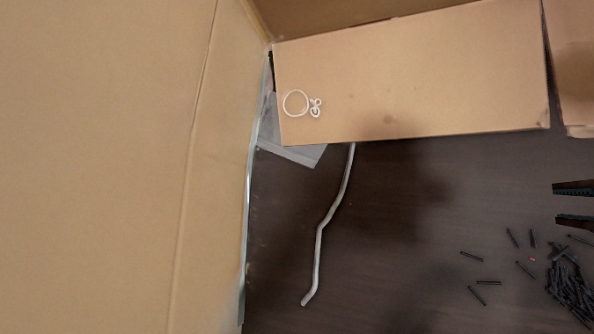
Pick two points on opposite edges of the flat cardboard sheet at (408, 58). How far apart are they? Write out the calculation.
Actual span ~ 18.8 cm
Opposite edges: (405, 15), (415, 137)
Span in pixels = sqrt((415 - 405)**2 + (137 - 15)**2) = 122 px
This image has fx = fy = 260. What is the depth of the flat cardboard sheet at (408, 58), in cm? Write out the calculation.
Distance = focal length * actual span / span in pixels = 260 * 18.8 / 122 = 40.1 cm
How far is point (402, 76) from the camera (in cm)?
38.4
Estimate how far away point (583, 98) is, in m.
0.318
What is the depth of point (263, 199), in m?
0.433
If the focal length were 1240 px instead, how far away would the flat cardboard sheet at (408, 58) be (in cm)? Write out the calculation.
Distance = focal length * actual span / span in pixels = 1240 * 18.8 / 122 = 191.1 cm
